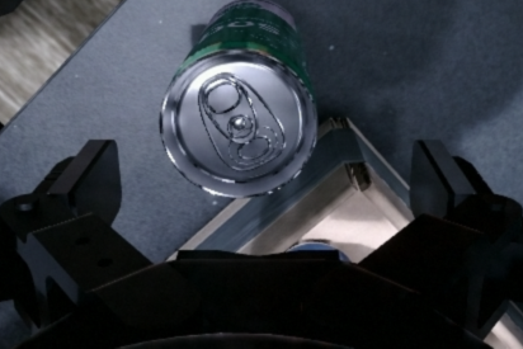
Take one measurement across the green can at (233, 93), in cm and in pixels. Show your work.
Actual span ≈ 5.0 cm
Edges: (184, 61), (314, 145)
Apparent span = √((314 - 184)² + (145 - 61)²) = 155 px
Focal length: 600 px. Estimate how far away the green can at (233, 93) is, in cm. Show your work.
Depth = focal length × actual span / apparent span = 600 × 5.0 / 155 = 19.4 cm
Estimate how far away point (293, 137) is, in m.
0.202
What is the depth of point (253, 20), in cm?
23.7
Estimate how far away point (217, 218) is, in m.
0.341
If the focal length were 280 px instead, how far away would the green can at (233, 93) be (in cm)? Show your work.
Depth = focal length × actual span / apparent span = 280 × 5.0 / 155 = 9.0 cm
